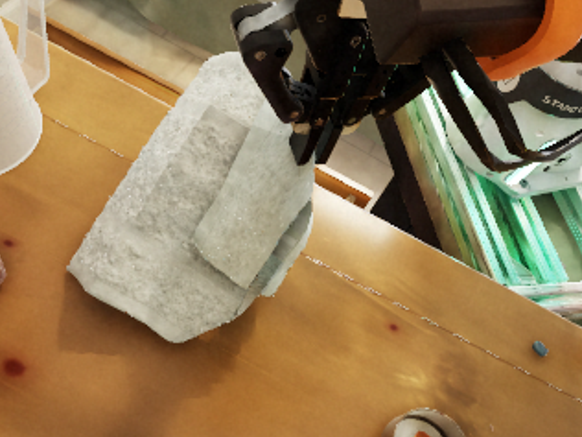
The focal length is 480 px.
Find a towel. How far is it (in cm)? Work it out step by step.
Position in the image: (192, 214)
Edge pixels: (138, 155), (294, 259)
Span in the image = √((294 − 138)² + (259 − 155)²) = 187 px
True span ≈ 14.8 cm
Distance = focal length × true span ÷ span in the image = 480 × 14.8 ÷ 187 = 38.0 cm
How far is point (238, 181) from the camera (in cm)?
34.7
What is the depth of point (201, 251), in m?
0.359
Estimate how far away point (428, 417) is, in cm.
40.0
